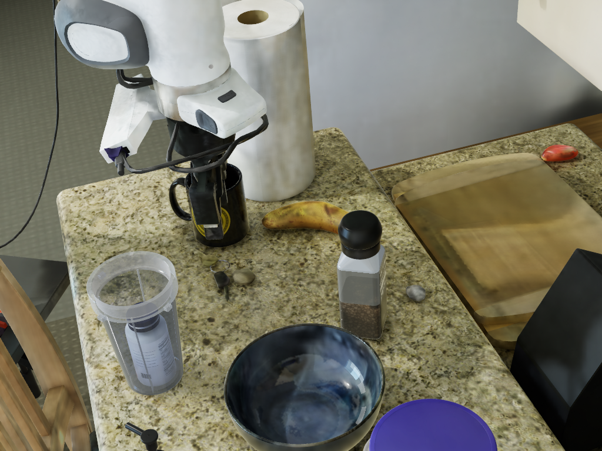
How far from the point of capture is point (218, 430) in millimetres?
1057

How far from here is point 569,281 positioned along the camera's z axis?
111.1cm

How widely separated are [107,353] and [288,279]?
266 millimetres

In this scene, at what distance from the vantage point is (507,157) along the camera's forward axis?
1.633 meters

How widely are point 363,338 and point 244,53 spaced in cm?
42.7

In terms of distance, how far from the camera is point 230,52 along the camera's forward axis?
1260mm

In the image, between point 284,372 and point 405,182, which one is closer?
point 284,372

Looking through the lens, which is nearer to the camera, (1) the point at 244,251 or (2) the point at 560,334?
(2) the point at 560,334

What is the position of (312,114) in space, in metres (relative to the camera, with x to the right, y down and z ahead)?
(0.038, -0.367, 2.968)

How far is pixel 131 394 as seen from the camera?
1114 mm

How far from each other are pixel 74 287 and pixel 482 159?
0.768m

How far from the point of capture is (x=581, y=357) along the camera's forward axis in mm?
1071

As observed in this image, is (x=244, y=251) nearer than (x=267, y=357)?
No

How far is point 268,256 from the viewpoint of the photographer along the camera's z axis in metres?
1.305

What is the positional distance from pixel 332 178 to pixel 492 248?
0.905ft

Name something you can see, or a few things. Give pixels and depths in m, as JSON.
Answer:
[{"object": "banana", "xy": [308, 219], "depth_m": 1.331}, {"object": "clear plastic cup", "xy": [156, 357], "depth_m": 1.064}, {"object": "pepper mill", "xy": [360, 275], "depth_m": 1.089}, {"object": "dark blue bowl", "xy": [269, 402], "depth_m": 1.074}]

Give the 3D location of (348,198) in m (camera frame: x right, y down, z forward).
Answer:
(0.074, -0.043, 1.403)

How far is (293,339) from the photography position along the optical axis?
1.097m
